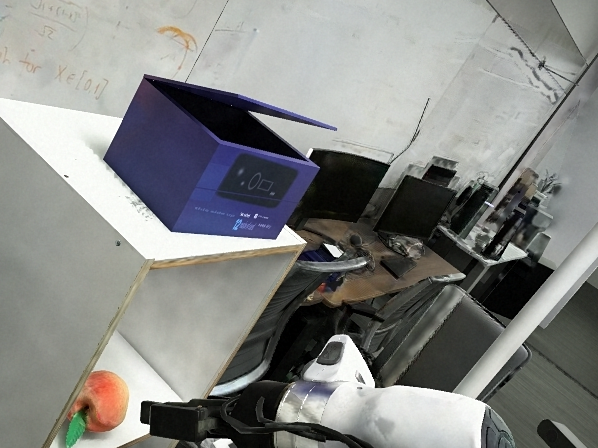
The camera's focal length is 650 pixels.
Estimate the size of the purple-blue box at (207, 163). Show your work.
Actual size ≈ 22.2 cm
Endpoints: (116, 132), (302, 196)
Size in the image = √((302 - 116)² + (196 - 132)²) = 197 px
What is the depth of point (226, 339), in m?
0.879
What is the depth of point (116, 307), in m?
0.582
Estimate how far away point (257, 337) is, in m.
2.235
